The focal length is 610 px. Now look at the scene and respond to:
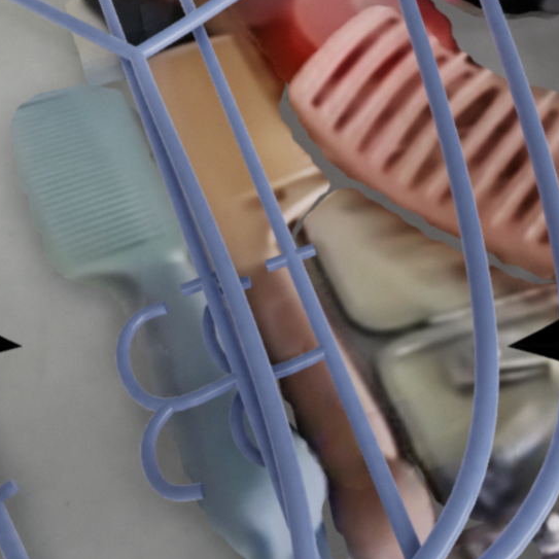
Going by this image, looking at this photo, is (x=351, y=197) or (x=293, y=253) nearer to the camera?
(x=293, y=253)

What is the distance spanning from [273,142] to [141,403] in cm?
11.0

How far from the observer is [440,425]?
0.163 meters

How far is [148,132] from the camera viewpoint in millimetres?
210

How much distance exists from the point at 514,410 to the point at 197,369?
8.8cm

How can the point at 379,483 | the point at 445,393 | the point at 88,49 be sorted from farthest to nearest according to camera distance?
1. the point at 88,49
2. the point at 445,393
3. the point at 379,483

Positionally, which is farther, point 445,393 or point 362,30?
point 362,30

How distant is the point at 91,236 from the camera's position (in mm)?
202

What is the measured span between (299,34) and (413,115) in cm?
6.3

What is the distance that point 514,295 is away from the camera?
0.191 m

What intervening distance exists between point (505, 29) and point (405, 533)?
0.548ft

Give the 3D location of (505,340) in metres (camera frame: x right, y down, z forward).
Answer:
(0.066, 0.018, 0.180)

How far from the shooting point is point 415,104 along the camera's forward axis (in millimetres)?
221

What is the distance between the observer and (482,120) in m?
0.218

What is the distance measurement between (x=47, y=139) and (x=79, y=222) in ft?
0.149

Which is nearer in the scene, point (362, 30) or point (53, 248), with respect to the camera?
point (53, 248)

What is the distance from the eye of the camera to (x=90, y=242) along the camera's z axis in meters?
0.200

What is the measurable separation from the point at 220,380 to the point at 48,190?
10.2 centimetres

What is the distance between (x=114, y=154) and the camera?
0.226m

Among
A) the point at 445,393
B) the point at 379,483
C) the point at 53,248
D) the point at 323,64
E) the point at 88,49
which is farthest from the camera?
the point at 88,49

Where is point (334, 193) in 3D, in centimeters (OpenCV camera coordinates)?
(1.9, -3.0, 21.5)

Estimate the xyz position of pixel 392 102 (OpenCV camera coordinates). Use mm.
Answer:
(39, -61, 220)

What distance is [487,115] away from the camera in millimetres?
220
